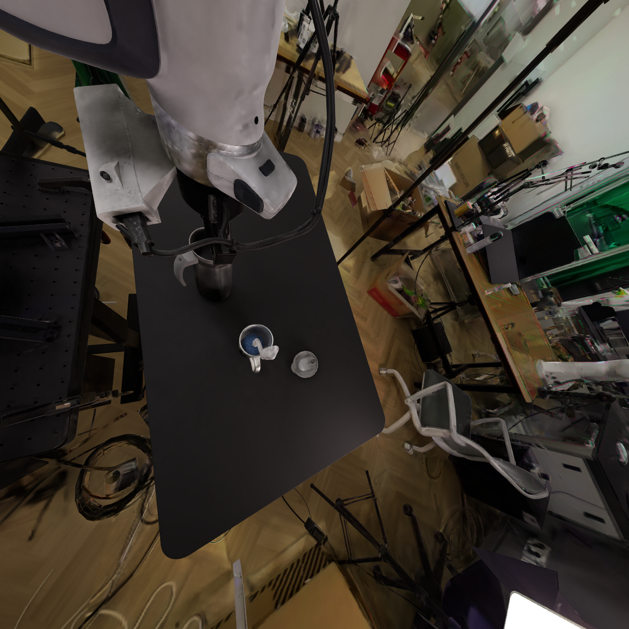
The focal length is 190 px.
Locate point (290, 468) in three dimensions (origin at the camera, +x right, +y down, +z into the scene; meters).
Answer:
(-0.068, 0.441, 0.542)

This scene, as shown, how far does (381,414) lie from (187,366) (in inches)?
26.72

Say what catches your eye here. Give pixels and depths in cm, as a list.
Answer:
- cleaning brush (253, 348): 50.0 cm
- plastic mug lid (307, 363): 64.1 cm

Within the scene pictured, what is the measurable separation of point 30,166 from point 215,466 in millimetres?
840

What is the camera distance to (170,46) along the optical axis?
0.110 m

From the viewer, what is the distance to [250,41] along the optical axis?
4.46 inches

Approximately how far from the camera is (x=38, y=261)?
1.322ft

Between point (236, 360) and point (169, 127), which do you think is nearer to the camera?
point (169, 127)

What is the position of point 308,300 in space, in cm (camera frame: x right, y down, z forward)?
(-2.2, -5.4, 72.7)

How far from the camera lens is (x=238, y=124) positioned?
0.152m

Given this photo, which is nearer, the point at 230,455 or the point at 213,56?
the point at 213,56

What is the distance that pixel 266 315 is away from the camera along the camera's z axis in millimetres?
638

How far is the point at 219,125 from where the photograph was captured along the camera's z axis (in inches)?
5.76

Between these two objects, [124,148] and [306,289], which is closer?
[124,148]

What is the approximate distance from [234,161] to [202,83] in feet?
0.155

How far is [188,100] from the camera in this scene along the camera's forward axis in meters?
0.133

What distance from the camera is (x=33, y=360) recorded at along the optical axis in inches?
14.16

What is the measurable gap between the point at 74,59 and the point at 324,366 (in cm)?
68.2
